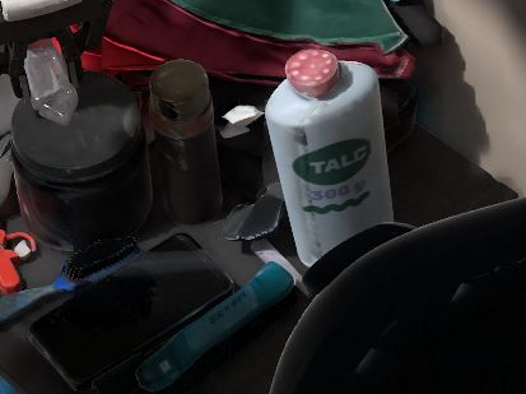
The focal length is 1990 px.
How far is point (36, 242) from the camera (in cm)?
182.6
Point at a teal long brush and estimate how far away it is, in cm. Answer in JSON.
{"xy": [214, 347], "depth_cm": 170.8}
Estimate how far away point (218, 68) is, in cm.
182.5
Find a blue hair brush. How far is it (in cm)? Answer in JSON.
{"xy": [94, 262], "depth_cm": 177.8}
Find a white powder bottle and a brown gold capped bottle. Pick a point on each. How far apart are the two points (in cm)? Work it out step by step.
White powder bottle: pixel (325, 174), depth ≈ 169.9 cm
Brown gold capped bottle: pixel (186, 149), depth ≈ 175.3 cm
Gap across the image ≈ 12.4 cm
Depth gap = 175.3 - 169.9 = 5.4 cm
Total distance = √(gap across the image² + depth gap²) = √(12.4² + 5.4²) = 13.5 cm
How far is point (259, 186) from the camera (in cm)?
182.3
